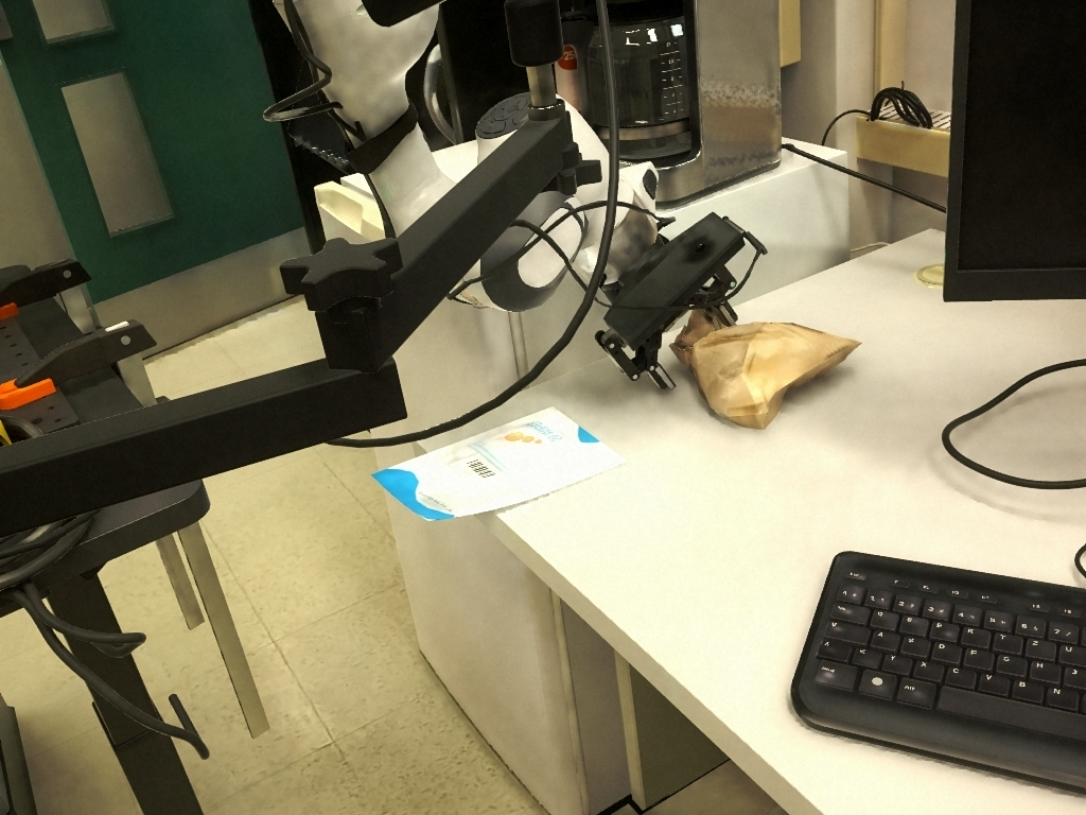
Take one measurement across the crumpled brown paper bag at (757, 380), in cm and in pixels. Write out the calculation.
Real size ≈ 10.8 cm
Edge pixels: (749, 428), (769, 322)
Size in the image = √((769 - 749)² + (428 - 322)²) = 108 px
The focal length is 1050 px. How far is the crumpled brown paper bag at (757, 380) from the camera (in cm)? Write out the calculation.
Distance = focal length × real size / size in the image = 1050 × 10.8 / 108 = 105.0 cm
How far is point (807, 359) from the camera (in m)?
0.993
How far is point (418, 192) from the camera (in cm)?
91.2
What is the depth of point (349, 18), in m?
0.710
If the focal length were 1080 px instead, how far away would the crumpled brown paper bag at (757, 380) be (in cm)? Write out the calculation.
Distance = focal length × real size / size in the image = 1080 × 10.8 / 108 = 108.0 cm
